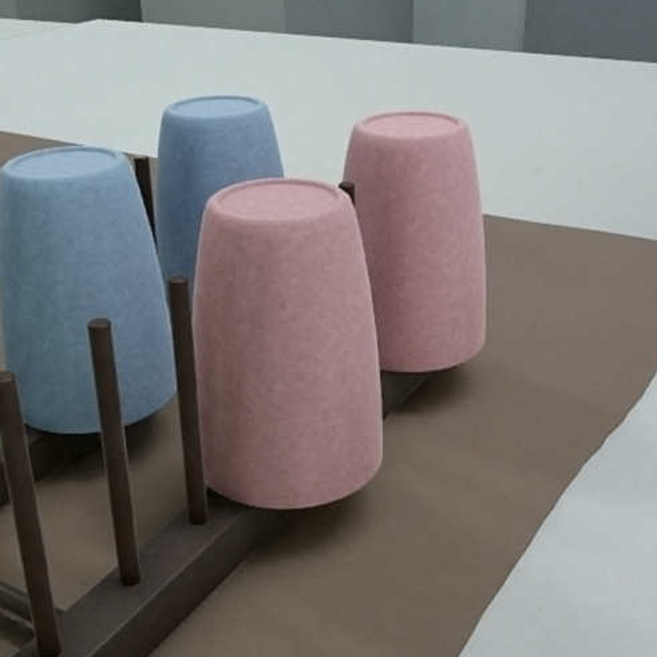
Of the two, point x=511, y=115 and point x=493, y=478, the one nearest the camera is point x=493, y=478.
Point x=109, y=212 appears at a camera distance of 387 millimeters.
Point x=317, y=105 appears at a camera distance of 1044 millimeters.
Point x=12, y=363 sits 411 millimeters from the camera.
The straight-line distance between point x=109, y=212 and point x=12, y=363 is 81 millimeters.
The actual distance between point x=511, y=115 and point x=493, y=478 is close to 644 millimeters.
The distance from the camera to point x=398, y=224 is 432 millimeters.
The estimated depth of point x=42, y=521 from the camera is 396 millimeters.
